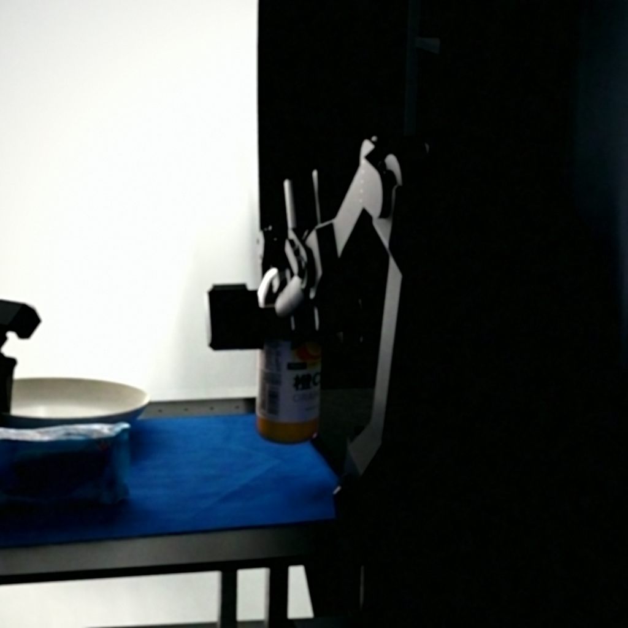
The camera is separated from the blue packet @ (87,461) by 1.7 m.
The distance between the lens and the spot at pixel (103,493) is 1.7 m.
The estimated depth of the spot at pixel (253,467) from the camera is 1.8 m.
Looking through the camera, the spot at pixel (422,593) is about 1.4 m away.
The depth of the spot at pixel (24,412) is 1.9 m.
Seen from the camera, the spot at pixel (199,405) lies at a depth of 2.0 m.
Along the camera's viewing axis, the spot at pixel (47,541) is 1.6 m out.
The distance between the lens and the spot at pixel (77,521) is 1.7 m.
